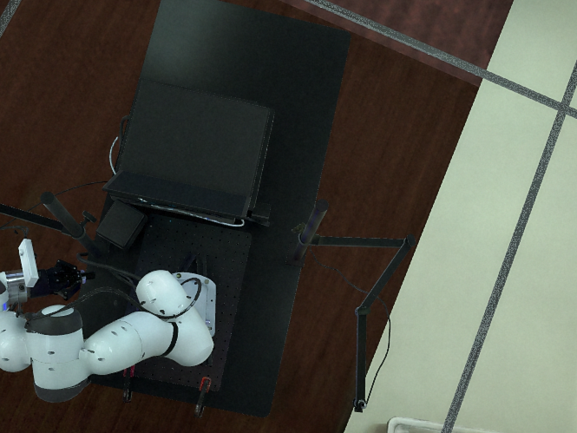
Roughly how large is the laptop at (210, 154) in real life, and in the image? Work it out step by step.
Real size ~ 37.3 cm
Opposite edges: (127, 136), (258, 165)
Size in the image = sqrt((258 - 127)**2 + (165 - 136)**2) = 134 px
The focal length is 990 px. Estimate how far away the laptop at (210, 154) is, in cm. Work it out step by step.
Depth = focal length * real size / size in the image = 990 * 37.3 / 134 = 275.6 cm
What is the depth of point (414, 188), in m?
3.88
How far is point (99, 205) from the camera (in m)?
3.69
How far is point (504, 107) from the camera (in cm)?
401.4
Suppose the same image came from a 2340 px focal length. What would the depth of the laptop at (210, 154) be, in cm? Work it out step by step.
Depth = focal length * real size / size in the image = 2340 * 37.3 / 134 = 651.4 cm
